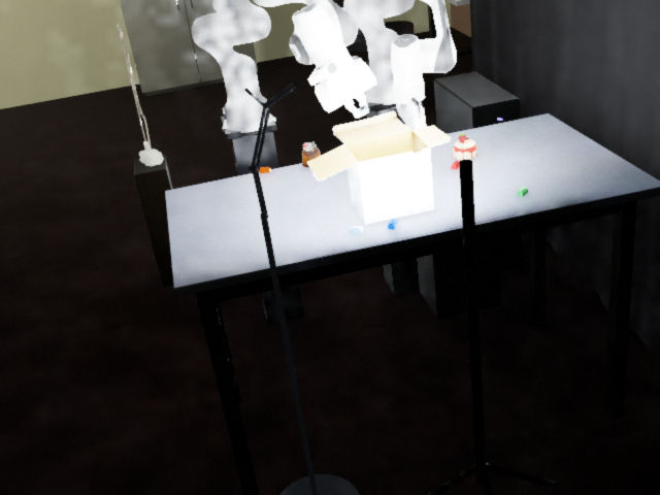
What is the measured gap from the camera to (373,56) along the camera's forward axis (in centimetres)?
266.0

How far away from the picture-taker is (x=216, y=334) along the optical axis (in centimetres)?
188.1

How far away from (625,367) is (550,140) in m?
0.680

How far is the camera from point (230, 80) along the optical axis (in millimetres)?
2580

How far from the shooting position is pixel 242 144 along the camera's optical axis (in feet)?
8.705

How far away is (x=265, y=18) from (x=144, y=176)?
91.1 centimetres

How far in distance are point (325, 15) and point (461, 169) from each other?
2.217ft

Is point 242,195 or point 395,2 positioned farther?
point 395,2

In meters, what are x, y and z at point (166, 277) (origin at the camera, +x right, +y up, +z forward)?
(-0.690, -0.128, 3.320)

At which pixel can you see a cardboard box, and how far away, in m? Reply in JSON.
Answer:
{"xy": [392, 166], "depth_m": 1.894}

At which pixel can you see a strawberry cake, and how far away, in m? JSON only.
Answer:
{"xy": [460, 147], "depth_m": 2.223}

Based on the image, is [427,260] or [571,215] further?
[427,260]

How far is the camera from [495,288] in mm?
2858

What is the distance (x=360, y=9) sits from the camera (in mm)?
2539

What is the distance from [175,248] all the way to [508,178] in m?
0.885

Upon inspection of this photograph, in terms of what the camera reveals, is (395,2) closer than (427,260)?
Yes

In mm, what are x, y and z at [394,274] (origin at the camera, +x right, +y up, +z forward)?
(247, -105, 3012)

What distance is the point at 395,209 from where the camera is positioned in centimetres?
194.7

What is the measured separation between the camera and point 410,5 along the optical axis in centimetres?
263.0
